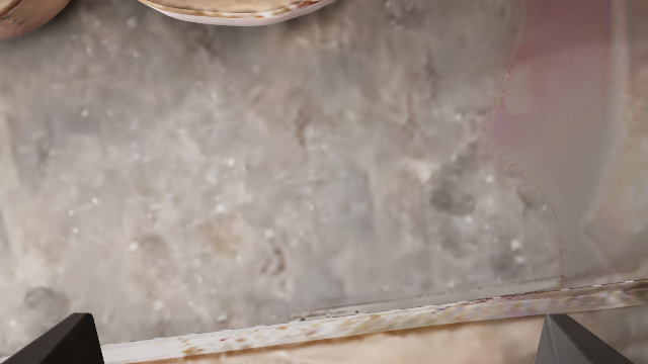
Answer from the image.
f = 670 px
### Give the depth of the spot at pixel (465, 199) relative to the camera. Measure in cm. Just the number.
17.9

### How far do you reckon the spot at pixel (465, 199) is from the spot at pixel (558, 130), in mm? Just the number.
30

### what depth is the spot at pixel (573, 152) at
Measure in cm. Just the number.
17.8

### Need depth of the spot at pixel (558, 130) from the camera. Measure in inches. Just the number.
7.0

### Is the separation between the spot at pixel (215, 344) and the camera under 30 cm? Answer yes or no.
Yes

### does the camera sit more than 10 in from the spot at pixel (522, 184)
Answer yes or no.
No

